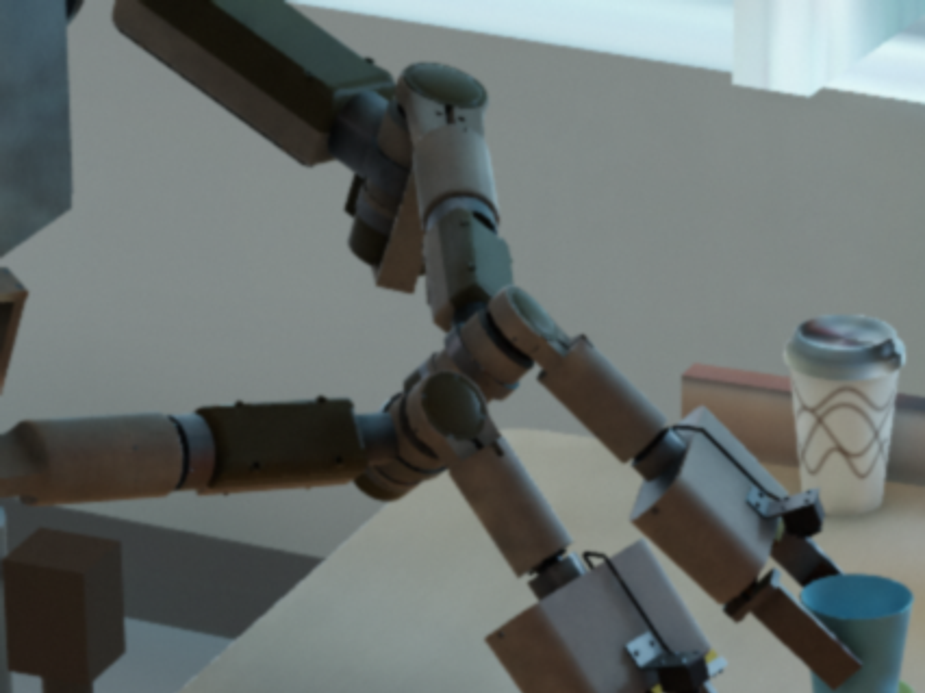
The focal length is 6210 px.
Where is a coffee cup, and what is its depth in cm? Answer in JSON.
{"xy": [858, 429], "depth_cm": 483.8}
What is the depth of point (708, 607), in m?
4.706
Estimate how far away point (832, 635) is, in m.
4.056
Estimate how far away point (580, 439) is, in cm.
500.9
